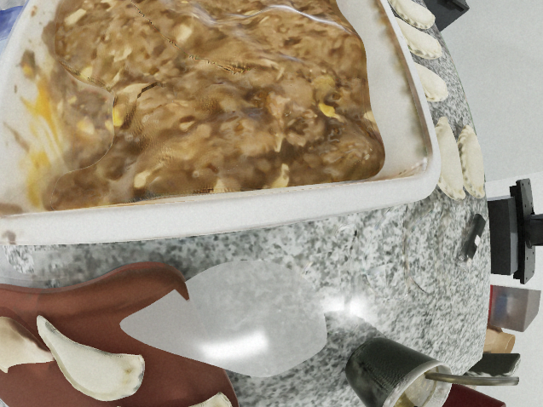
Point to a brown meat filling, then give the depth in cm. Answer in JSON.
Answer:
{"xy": [100, 37], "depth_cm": 13.5}

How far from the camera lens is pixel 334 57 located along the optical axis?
17.0 cm

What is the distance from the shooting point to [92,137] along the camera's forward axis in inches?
6.66

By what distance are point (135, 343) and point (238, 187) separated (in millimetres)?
147

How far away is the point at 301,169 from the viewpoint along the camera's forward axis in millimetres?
159

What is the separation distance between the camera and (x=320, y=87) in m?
0.169

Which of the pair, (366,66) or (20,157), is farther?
(366,66)

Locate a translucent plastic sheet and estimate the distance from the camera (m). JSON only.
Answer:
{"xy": [233, 297], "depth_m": 0.184}

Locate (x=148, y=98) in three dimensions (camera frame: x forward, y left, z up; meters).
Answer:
(0.151, 0.087, 0.072)

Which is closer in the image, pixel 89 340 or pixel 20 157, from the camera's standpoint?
pixel 20 157

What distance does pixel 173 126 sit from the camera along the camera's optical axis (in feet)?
0.482

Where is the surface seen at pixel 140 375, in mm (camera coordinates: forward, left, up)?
(140, 100, -129)

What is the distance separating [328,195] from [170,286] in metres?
0.129

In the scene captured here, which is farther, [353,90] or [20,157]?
[353,90]

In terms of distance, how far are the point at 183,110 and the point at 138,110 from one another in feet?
0.116

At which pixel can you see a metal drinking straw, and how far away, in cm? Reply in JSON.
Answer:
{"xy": [475, 382], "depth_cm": 11.0}

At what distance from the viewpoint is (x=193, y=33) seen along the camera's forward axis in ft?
0.510

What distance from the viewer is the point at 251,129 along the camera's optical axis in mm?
142

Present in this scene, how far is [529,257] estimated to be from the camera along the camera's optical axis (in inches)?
11.21

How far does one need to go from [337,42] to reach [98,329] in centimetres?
29.5
